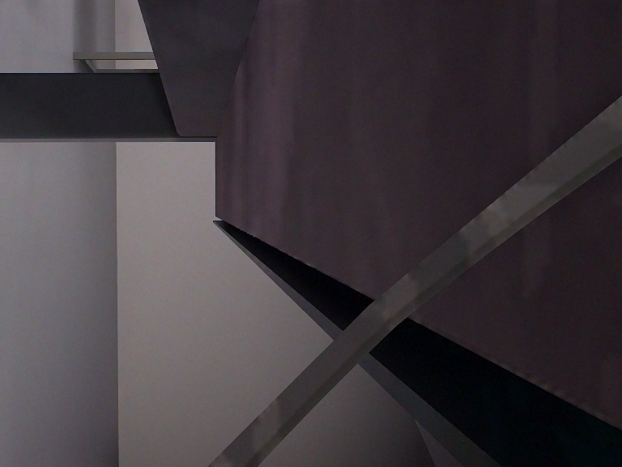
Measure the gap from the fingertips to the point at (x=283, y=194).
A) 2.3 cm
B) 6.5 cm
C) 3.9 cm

B

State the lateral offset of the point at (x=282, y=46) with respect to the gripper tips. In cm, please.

0.9 cm right

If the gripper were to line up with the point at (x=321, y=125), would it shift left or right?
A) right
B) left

A

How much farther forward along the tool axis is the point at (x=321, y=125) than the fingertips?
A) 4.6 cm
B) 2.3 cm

B

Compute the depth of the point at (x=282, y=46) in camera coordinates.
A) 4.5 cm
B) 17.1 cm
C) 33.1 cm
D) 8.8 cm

B

